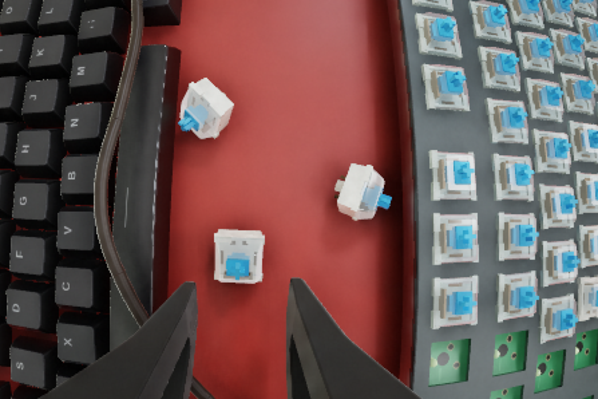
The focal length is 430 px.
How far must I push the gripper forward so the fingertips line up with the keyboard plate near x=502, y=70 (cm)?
approx. 4.4 centimeters
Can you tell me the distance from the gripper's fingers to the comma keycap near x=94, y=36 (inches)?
approx. 4.1 inches
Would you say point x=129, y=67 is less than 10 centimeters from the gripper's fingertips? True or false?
true
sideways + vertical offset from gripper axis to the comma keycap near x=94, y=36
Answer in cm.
left 5.6 centimeters / up 5.8 centimeters
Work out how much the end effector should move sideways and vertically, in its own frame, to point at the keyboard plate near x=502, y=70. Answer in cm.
right 8.4 centimeters / up 5.4 centimeters
